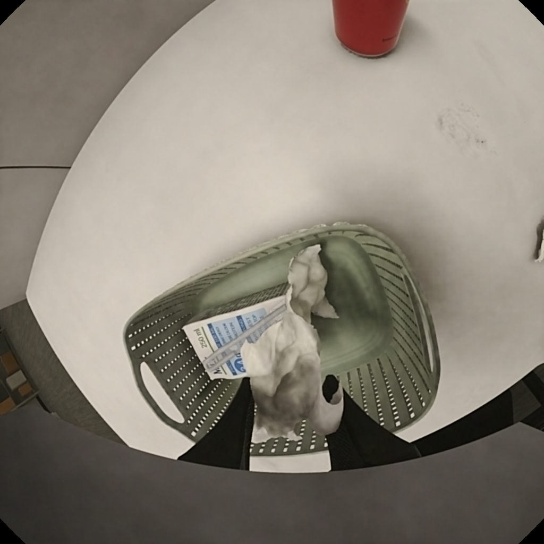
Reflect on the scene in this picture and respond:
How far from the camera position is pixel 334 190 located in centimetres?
19.6

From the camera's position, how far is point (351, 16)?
0.10 metres

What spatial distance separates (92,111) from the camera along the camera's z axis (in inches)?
8.30

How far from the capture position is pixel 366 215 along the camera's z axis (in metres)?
0.19

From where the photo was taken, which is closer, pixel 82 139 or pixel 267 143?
pixel 267 143

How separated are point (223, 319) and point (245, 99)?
0.20m

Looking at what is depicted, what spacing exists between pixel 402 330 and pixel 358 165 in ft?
0.45

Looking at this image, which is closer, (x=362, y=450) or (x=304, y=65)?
(x=362, y=450)

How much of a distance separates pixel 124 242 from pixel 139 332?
13.2 centimetres

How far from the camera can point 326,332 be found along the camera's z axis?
22.3 centimetres

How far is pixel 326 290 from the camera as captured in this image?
214 mm

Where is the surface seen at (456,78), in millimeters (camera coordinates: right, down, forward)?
(166, -174, 136)

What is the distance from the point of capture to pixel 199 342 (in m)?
0.22

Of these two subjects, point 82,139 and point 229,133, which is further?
point 82,139

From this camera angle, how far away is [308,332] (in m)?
0.11

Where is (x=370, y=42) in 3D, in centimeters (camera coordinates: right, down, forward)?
(7.6, -17.8, 12.8)

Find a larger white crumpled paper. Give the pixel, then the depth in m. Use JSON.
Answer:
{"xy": [281, 405], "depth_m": 0.113}

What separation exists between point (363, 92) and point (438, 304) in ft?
0.65
